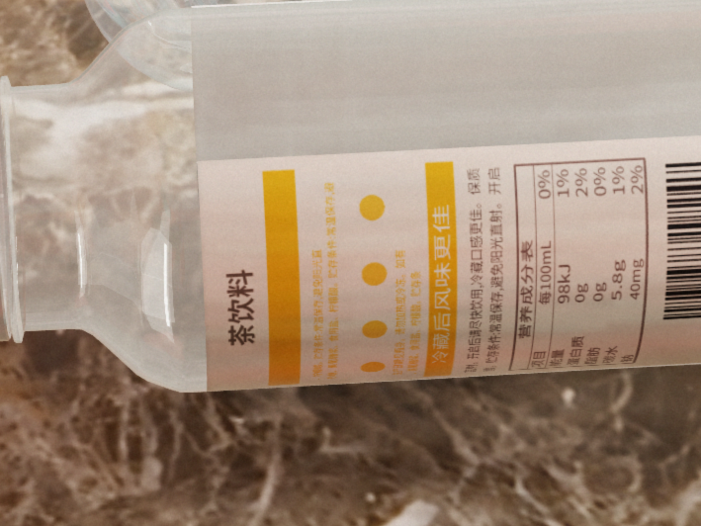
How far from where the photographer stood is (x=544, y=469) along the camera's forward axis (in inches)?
18.92

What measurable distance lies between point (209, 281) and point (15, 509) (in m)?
0.048

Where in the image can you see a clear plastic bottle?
(118, 181)

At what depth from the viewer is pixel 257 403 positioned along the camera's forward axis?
49.2 centimetres

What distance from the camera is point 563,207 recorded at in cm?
45.9

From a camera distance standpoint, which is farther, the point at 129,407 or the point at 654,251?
the point at 129,407

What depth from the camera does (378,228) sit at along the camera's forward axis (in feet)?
1.500

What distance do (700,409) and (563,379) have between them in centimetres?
2.2

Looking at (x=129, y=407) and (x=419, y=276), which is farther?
(x=129, y=407)

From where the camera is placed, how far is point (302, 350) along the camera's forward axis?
1.534 feet

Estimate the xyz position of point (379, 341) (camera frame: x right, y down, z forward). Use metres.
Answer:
(0.004, 0.012, 0.467)

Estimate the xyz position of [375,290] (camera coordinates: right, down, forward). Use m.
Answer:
(0.004, 0.004, 0.461)

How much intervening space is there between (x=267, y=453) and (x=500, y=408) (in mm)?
37

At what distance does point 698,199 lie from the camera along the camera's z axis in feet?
1.509

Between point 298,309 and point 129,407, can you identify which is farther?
point 129,407

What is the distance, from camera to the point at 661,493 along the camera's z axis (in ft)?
1.562

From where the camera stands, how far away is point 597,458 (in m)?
0.482

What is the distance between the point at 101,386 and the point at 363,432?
42 millimetres
